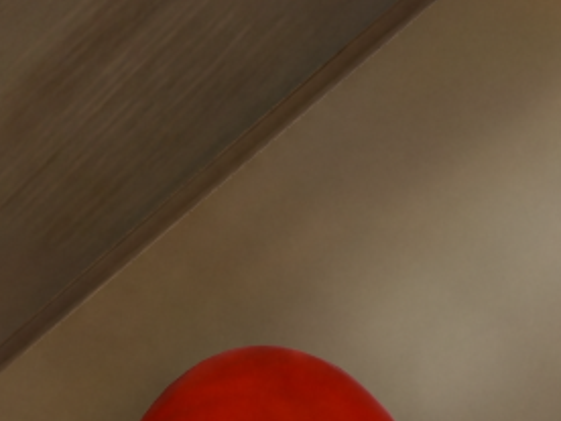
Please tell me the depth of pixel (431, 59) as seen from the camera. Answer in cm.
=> Roughly 19cm.
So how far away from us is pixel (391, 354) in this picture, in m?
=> Somewhere near 0.22m.
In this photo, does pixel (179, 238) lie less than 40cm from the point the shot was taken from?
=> Yes
